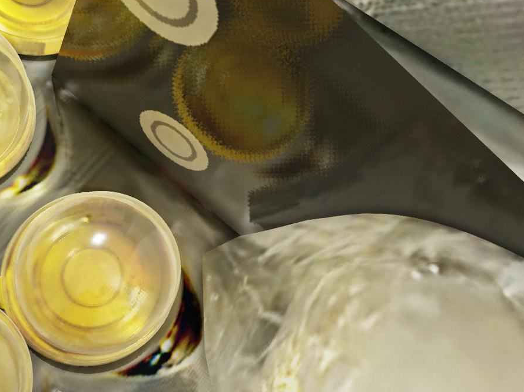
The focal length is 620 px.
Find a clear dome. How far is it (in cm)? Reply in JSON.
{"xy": [131, 297], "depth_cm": 21.4}
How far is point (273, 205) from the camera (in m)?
0.245
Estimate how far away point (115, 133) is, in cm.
27.7
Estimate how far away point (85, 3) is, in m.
0.209
